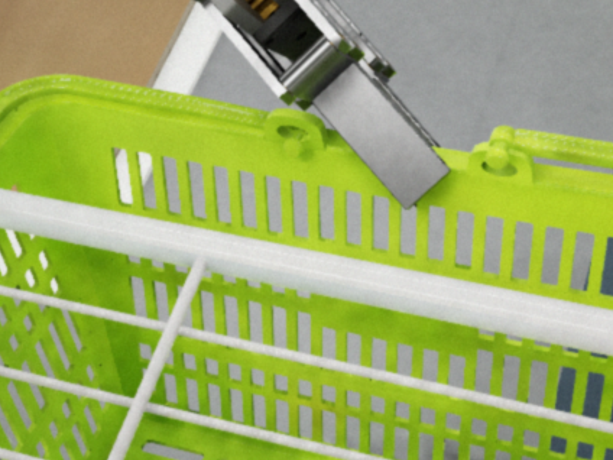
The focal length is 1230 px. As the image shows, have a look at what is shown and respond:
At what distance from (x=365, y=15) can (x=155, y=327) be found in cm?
136.4

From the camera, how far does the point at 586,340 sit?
0.333 metres

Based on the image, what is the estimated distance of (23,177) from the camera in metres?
0.531

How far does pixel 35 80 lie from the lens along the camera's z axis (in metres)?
0.539

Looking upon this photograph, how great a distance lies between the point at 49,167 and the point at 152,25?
3.900ft

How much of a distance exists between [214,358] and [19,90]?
0.155 meters

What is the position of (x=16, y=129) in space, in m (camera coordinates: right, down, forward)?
(-0.123, -0.042, 0.524)

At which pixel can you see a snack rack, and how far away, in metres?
(526, 308), 0.337 metres

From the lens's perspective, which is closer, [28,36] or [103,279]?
[103,279]

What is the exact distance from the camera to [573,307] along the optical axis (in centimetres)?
33.6

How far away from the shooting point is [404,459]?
4.262ft

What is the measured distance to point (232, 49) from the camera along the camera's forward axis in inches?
66.09

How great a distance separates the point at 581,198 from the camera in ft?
1.542

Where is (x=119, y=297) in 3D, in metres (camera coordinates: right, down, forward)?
(-0.089, 0.032, 0.589)

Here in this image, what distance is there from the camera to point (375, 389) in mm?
563

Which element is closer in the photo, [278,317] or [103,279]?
[103,279]

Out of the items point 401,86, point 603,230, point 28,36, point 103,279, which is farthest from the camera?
point 28,36

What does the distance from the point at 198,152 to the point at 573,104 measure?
1.086 m
